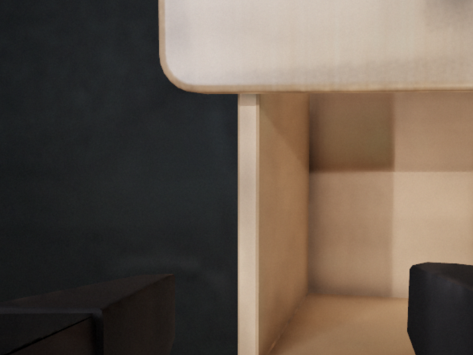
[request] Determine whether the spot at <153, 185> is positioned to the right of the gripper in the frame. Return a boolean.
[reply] false
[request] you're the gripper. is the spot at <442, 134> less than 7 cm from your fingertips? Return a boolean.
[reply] false
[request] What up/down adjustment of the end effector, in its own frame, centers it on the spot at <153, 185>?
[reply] 4.6 cm down
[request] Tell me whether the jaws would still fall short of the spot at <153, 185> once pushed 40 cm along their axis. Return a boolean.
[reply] false
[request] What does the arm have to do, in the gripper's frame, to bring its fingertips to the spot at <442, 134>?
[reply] 5.6 cm right, 1.4 cm down, 14.2 cm forward
